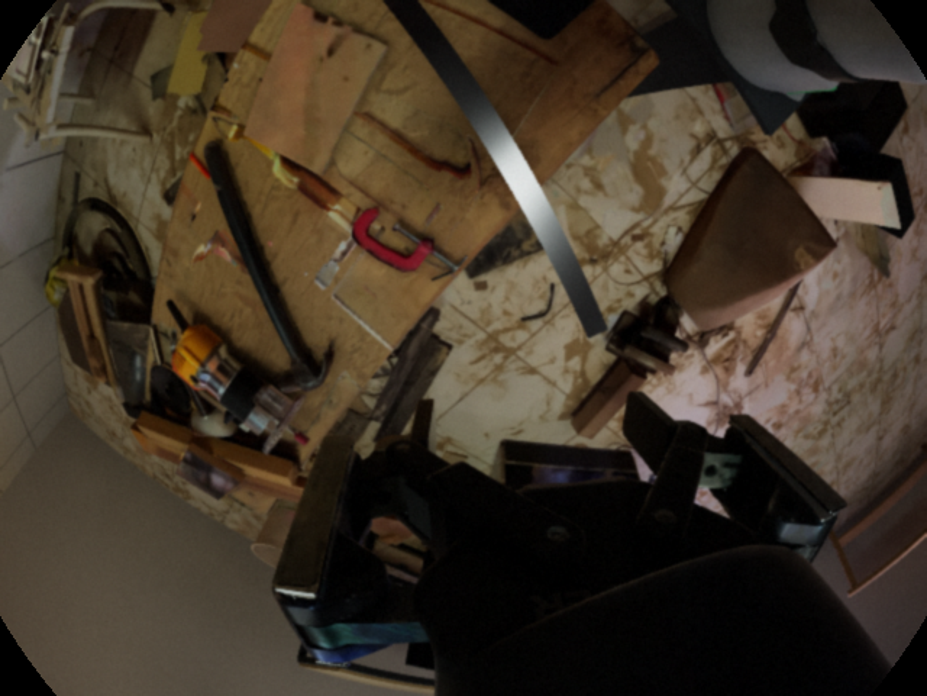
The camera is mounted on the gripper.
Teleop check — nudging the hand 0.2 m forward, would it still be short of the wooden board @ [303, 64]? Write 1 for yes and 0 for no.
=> 0
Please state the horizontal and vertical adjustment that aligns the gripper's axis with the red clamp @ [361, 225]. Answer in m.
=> left: 0.131 m / up: 0.094 m
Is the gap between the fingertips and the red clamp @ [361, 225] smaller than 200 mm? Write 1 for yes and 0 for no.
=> 0
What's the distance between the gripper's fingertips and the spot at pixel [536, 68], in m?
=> 0.298 m
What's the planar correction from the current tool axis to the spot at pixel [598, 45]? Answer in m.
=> right: 0.097 m / up: 0.272 m
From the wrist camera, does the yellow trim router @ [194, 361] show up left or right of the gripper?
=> left
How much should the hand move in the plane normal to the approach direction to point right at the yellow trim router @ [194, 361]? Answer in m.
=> left: 0.376 m / down: 0.054 m
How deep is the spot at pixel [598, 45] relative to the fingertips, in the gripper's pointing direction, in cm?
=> 15.5 cm
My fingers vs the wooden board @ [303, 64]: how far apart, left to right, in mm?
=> left: 181 mm
